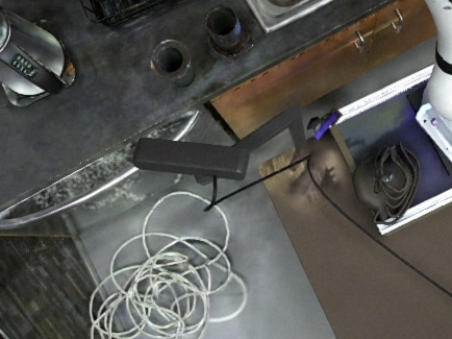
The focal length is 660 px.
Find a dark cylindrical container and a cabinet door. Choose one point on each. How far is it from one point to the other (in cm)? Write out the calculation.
Dark cylindrical container: pixel (217, 17), depth ≈ 135.7 cm
Cabinet door: pixel (332, 71), depth ≈ 190.1 cm
Offset in the image plane ≈ 28.8 cm
Depth offset = 190.1 - 135.7 = 54.4 cm
Straight-line distance = √(offset in the image plane² + depth offset²) = √(28.8² + 54.4²) = 61.6 cm
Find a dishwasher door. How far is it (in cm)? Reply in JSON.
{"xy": [85, 188], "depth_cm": 163.4}
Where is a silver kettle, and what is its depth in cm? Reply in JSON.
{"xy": [5, 49], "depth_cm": 122.4}
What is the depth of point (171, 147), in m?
0.983
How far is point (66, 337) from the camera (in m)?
2.273
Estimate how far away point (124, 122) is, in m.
1.436
